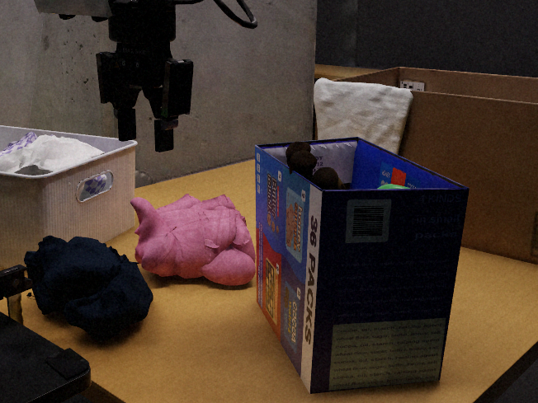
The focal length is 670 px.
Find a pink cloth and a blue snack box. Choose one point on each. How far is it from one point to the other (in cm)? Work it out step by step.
Pink cloth: pixel (188, 238), depth ≈ 101.4 cm
Blue snack box: pixel (340, 317), depth ≈ 72.0 cm
Gap across the image ≈ 18.4 cm
Depth gap = 101.4 − 72.0 = 29.4 cm
Total distance = √(gap across the image² + depth gap²) = √(18.4² + 29.4²) = 34.7 cm
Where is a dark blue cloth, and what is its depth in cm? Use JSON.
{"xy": [91, 269], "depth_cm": 86.6}
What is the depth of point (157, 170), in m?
1.565
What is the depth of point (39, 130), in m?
1.325
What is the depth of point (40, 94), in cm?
161.0
